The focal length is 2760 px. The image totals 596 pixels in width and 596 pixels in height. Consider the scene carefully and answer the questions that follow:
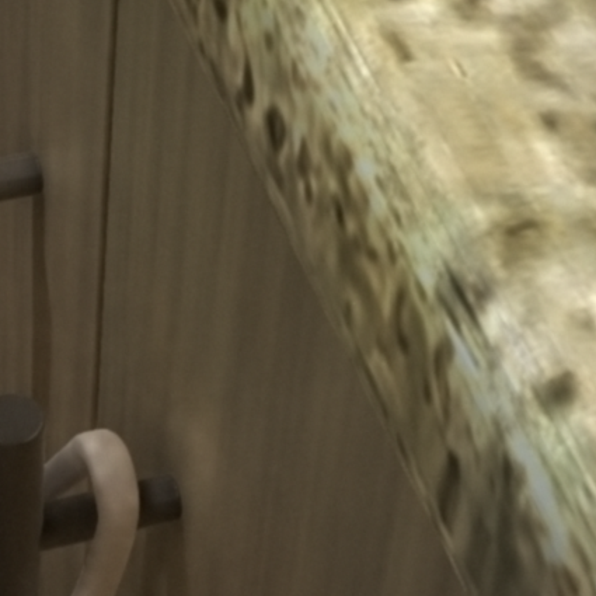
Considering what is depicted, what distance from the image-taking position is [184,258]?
0.474 meters

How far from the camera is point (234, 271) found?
0.447 m

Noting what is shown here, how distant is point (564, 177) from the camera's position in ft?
0.927

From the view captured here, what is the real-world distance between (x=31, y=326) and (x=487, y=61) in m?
0.324

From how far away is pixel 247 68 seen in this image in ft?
1.049

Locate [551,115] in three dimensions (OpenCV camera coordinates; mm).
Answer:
(27, -19, 289)

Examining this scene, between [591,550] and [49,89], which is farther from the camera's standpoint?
[49,89]

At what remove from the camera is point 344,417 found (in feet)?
1.337

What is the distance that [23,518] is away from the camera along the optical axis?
493mm

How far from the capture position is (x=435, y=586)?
0.384 m

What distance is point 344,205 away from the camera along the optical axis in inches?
11.70

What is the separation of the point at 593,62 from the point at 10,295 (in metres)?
0.342

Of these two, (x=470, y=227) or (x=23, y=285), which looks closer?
(x=470, y=227)

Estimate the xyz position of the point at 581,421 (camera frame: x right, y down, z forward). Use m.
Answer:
(0.027, 0.012, 0.261)

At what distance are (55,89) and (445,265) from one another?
10.73 inches

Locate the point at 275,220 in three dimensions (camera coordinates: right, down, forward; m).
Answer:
(-0.003, -0.012, 0.420)

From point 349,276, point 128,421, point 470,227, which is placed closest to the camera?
point 470,227

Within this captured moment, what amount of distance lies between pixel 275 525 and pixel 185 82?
7.4 cm

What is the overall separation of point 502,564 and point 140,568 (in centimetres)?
28.6

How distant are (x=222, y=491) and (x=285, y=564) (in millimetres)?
32

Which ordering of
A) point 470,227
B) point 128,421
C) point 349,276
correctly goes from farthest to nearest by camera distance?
point 128,421, point 349,276, point 470,227

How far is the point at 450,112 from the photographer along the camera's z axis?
0.944ft

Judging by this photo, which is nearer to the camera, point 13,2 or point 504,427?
point 504,427
